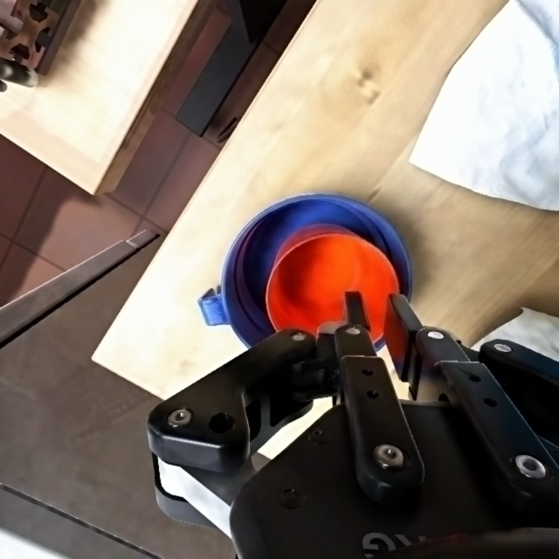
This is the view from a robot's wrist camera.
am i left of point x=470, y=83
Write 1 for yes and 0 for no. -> 1
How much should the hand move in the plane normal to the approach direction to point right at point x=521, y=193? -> right by 9.9 centimetres, then up by 4.5 centimetres
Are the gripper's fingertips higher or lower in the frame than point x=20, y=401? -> higher
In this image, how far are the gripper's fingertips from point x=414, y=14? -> 17.3 centimetres
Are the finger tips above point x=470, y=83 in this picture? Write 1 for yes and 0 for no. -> 0
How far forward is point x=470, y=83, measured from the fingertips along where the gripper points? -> 9.0 centimetres
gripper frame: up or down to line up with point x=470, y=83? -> up
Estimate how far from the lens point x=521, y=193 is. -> 22.6 centimetres
